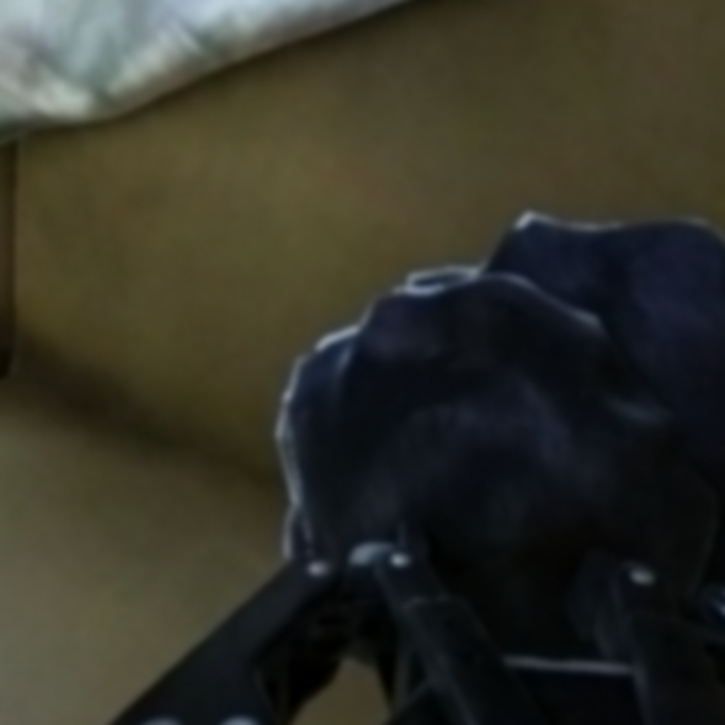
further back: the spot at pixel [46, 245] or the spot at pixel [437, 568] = the spot at pixel [46, 245]
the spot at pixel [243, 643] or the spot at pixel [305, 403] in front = the spot at pixel [243, 643]
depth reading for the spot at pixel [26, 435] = 361 mm
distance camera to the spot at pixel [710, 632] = 98 mm
